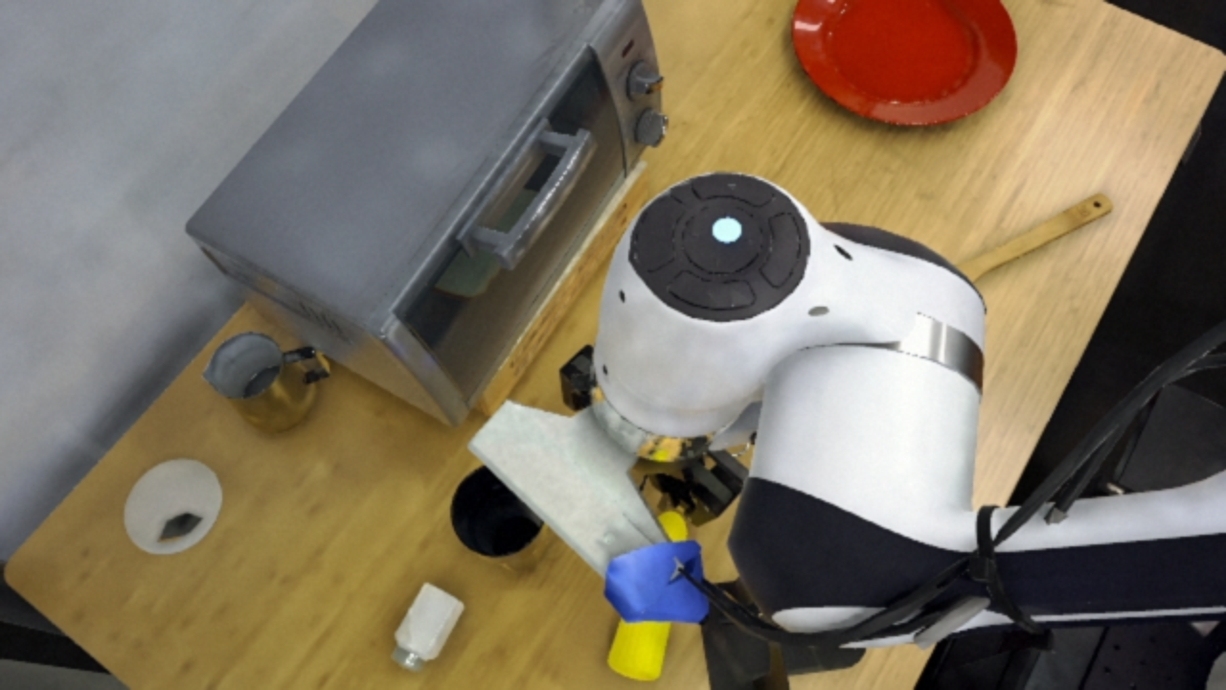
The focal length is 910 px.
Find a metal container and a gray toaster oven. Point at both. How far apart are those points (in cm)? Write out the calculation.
Metal container: pixel (272, 401), depth ≈ 84.1 cm
Gray toaster oven: pixel (384, 183), depth ≈ 71.6 cm
Difference in the image plane ≈ 22.5 cm
Depth difference = 84.1 - 71.6 = 12.5 cm
Straight-line distance = sqrt(difference in the image plane^2 + depth difference^2) = sqrt(22.5^2 + 12.5^2) = 25.7 cm
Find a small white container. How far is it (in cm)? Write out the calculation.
Location: (428, 621)
Edge pixels: (411, 653), (446, 592)
Apparent size = sqrt((446 - 411)^2 + (653 - 592)^2) = 70 px
True size ≈ 5.7 cm
Depth = focal length * true size / apparent size = 910 * 5.7 / 70 = 74.1 cm
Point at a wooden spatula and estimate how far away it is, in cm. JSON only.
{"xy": [997, 259], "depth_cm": 94.2}
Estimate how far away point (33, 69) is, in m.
0.69
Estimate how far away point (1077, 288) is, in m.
0.94
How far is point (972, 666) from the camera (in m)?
1.35
